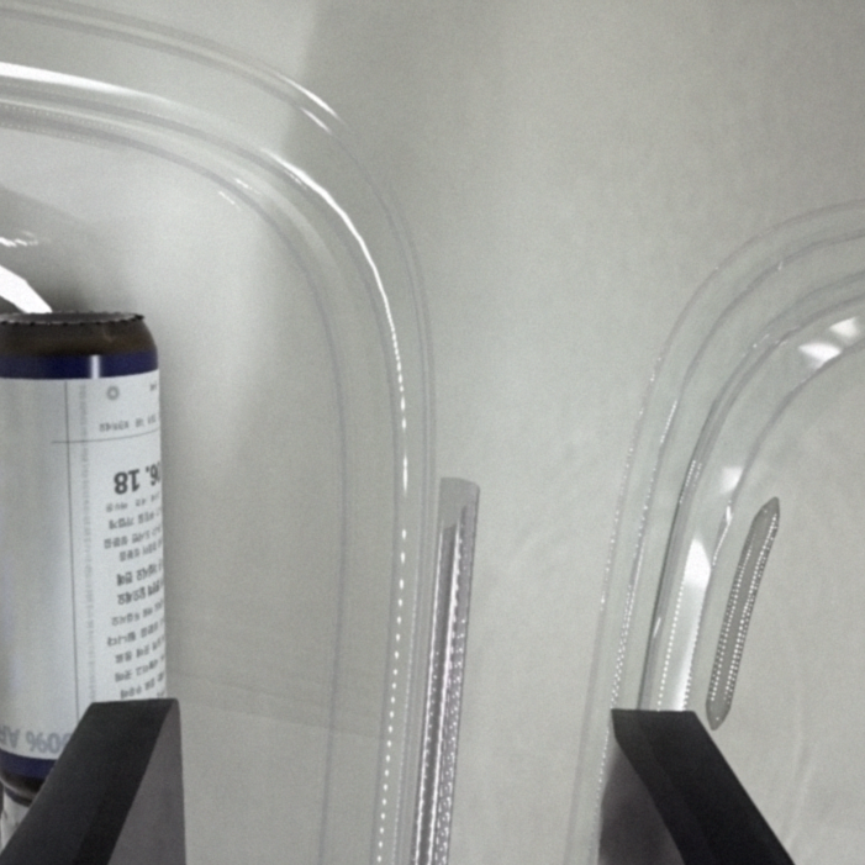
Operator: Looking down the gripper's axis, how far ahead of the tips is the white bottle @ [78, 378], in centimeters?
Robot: 6.1 cm.
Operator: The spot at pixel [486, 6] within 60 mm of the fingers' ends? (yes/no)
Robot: No.
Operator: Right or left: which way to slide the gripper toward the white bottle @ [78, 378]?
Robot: Left.
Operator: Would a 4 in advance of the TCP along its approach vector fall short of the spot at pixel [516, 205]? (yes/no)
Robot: Yes.
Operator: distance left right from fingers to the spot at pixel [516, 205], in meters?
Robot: 0.024 m to the right.
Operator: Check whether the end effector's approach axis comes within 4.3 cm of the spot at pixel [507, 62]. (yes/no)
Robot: No.
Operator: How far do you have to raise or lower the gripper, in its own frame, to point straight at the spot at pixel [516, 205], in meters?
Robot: 0.050 m up.
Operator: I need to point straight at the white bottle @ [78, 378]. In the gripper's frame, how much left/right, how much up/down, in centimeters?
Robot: 3.7 cm to the left / 2.9 cm up.
